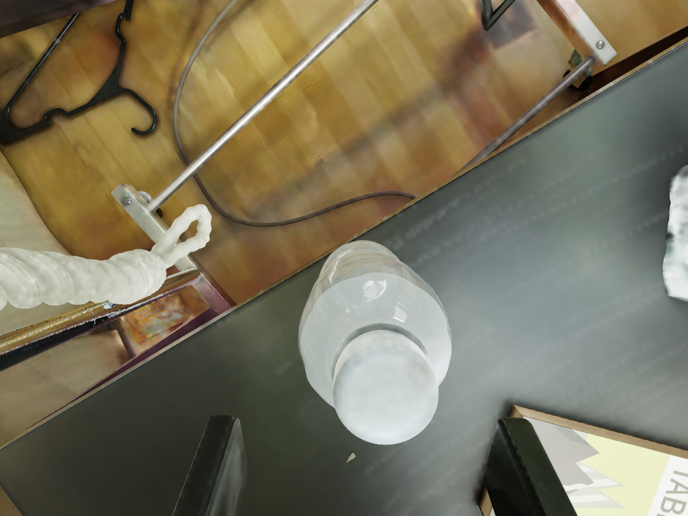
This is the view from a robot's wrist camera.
How far is the white rope @ (119, 285) away from the hanger @ (9, 130), in centimeters?

86.2 cm

Estimate the real-world distance between the point at (308, 187) and the point at (654, 454). Report lengths in centimeters.

60.7 cm

Need depth of the hanger @ (9, 130) from the camera. Report lengths in centimeters.

73.3 cm

what is distance of the white rope @ (119, 285) to the camera
Report lengths in centimeters.

11.9 cm

